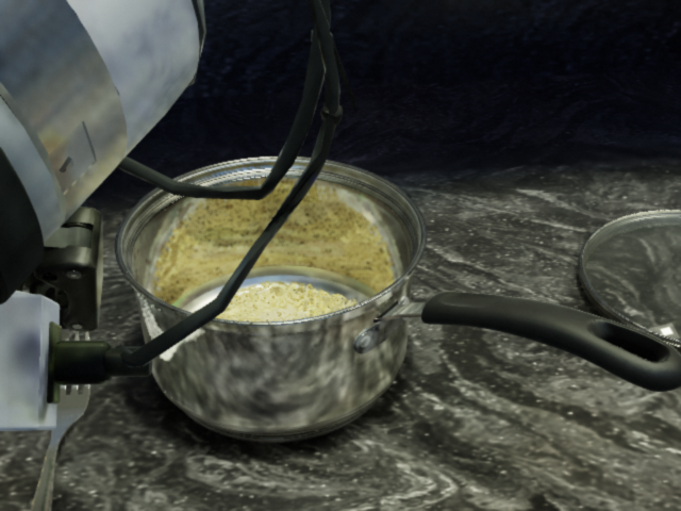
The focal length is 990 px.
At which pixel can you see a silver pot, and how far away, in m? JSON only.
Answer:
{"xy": [368, 244], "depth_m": 0.633}

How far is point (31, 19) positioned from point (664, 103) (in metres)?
0.84

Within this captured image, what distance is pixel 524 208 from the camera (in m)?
0.77

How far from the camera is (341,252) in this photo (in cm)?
65.2

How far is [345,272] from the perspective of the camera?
0.66 metres

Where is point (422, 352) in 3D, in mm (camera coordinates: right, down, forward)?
(52, 62, 626)

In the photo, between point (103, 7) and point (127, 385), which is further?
point (127, 385)

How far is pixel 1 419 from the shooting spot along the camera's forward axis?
0.27 meters

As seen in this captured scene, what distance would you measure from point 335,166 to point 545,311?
0.685 ft

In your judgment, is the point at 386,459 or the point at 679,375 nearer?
the point at 679,375

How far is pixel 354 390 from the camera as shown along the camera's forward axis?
543mm

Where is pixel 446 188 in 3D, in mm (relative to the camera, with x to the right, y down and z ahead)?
(86, -54, 797)

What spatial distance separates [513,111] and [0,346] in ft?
2.33

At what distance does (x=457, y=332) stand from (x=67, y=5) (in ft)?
1.63

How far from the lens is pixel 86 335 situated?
2.001 ft

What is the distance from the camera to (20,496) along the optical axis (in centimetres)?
52.9

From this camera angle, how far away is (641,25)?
0.96 m
